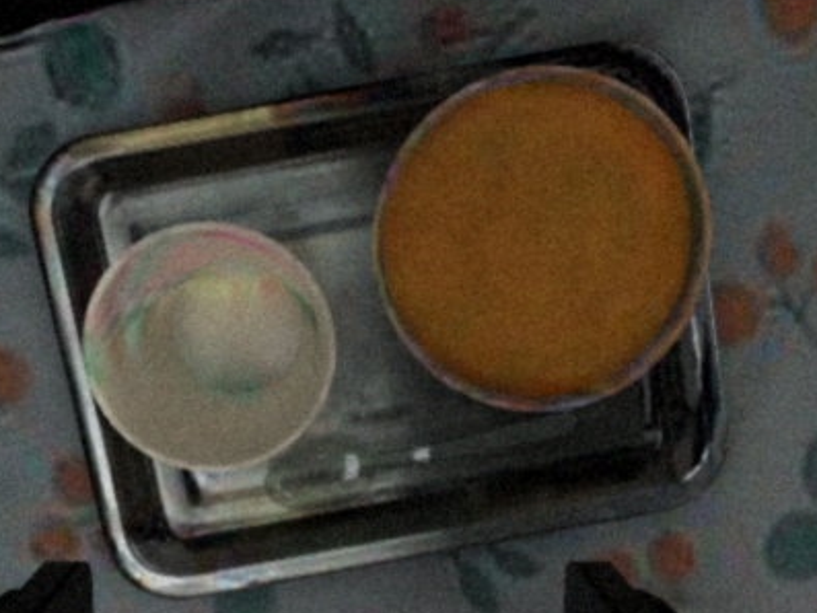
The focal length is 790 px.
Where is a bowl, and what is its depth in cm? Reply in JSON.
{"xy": [647, 361], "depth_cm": 27.8}
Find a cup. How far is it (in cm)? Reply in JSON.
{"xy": [182, 352], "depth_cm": 31.9}
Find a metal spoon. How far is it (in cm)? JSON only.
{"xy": [334, 486], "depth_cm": 33.1}
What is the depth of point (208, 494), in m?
0.333
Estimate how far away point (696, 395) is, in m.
0.320
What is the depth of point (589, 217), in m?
0.277
